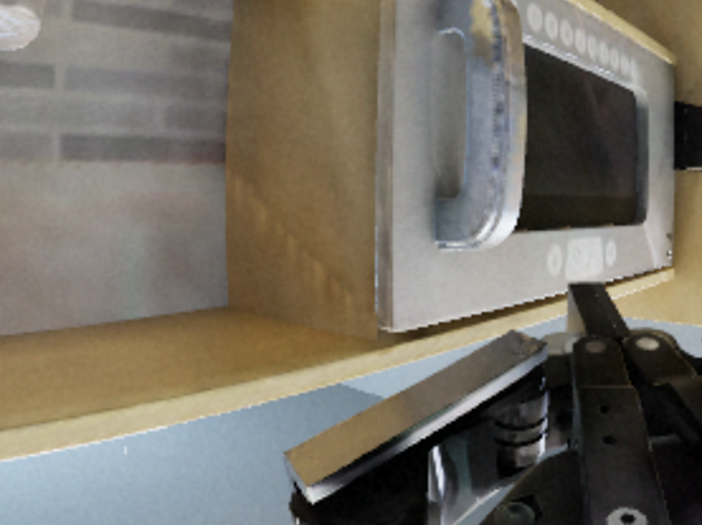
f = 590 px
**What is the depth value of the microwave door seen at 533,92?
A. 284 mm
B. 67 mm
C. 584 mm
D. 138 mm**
A

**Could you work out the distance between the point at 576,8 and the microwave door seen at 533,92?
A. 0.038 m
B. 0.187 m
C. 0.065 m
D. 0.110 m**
C

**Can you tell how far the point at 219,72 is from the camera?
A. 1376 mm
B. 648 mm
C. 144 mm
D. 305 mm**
D

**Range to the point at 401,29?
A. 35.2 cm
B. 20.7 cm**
B

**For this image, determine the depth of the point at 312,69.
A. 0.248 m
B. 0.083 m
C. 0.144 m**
A

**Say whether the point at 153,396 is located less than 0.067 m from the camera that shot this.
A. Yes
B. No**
B

